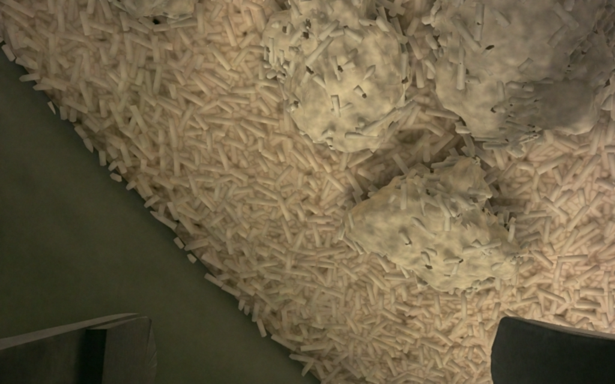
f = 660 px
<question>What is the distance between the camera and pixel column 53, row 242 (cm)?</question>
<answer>16.1</answer>
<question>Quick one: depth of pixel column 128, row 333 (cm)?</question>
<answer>10.4</answer>
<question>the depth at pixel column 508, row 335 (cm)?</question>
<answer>11.5</answer>
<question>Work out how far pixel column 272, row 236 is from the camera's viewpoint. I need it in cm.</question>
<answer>18.0</answer>
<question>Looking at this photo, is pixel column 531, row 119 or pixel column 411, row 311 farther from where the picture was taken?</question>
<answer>pixel column 411, row 311</answer>
